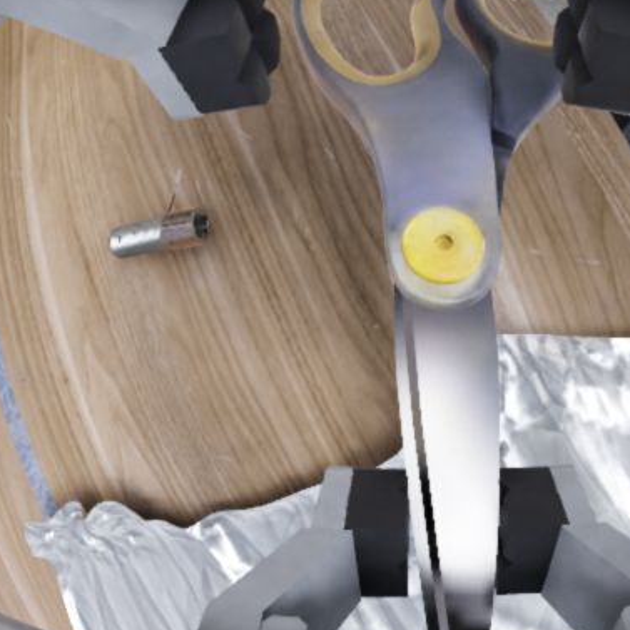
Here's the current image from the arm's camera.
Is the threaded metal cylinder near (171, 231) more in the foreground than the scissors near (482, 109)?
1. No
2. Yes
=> 1. No
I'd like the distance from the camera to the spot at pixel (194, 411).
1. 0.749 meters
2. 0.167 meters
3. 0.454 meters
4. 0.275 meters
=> 4. 0.275 meters
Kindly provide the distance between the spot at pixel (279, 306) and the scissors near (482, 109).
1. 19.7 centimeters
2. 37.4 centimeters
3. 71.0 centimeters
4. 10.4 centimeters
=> 1. 19.7 centimeters
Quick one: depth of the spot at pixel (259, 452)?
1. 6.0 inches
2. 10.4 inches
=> 2. 10.4 inches
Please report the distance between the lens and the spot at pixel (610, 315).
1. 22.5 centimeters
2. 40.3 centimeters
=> 1. 22.5 centimeters
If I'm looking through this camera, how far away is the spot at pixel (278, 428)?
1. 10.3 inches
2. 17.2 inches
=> 1. 10.3 inches
